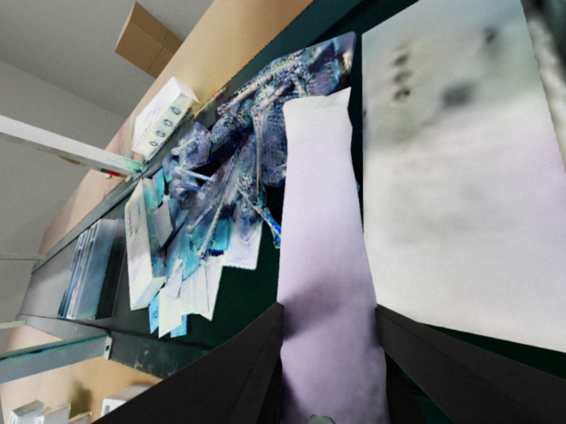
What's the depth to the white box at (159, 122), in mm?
~540mm
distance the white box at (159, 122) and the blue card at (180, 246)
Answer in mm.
~352mm
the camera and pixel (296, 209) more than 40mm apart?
yep
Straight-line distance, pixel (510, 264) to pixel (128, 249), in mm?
~632mm
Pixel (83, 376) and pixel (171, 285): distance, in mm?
~460mm
